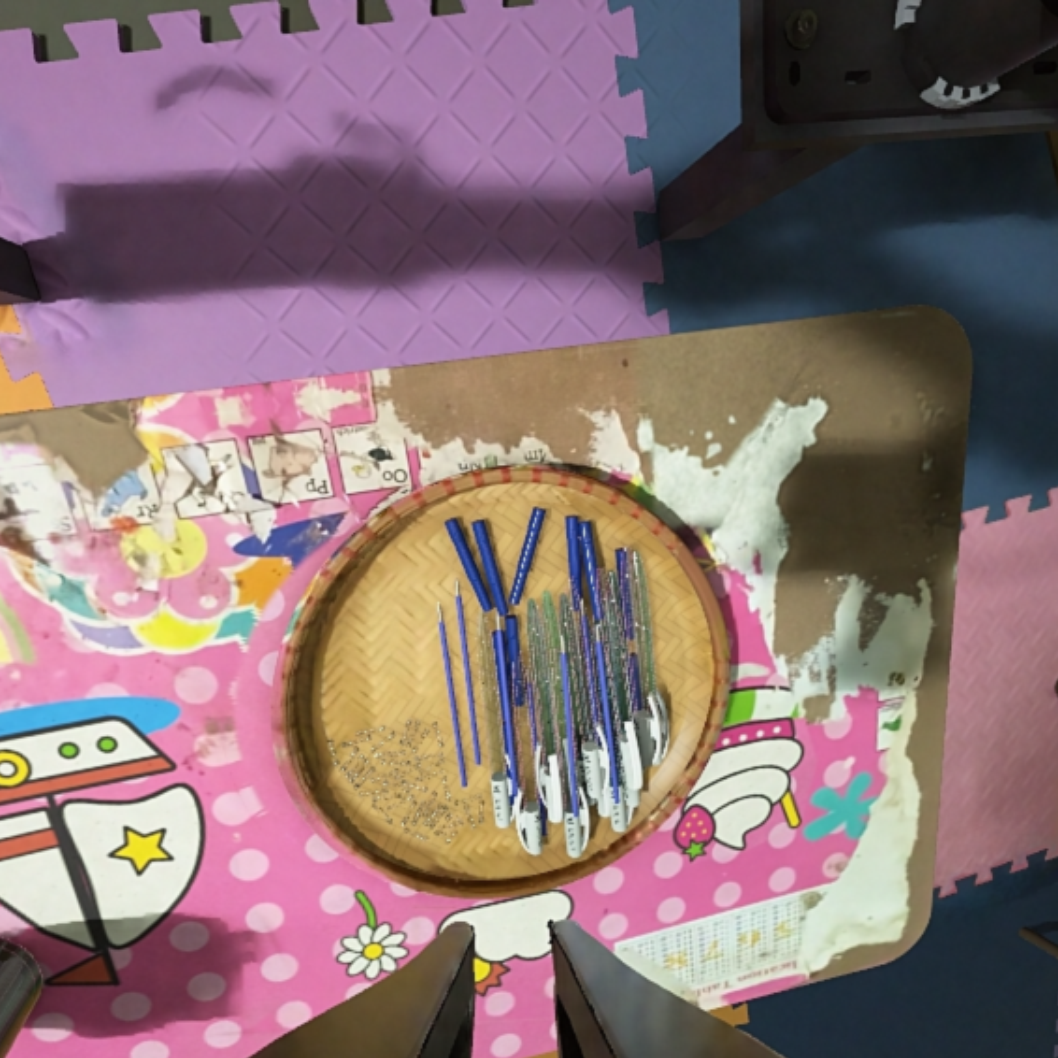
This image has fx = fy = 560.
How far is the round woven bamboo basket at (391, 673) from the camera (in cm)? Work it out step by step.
Real size ≈ 26.8 cm
Opposite edges: (334, 851), (664, 521)
Size in pixels = √((664 − 334)² + (851 − 521)²) = 467 px
Depth = focal length × real size ÷ size in pixels = 560 × 26.8 ÷ 467 = 32.1 cm
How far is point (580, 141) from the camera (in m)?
0.541
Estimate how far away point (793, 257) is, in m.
0.604
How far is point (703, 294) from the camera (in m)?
0.596
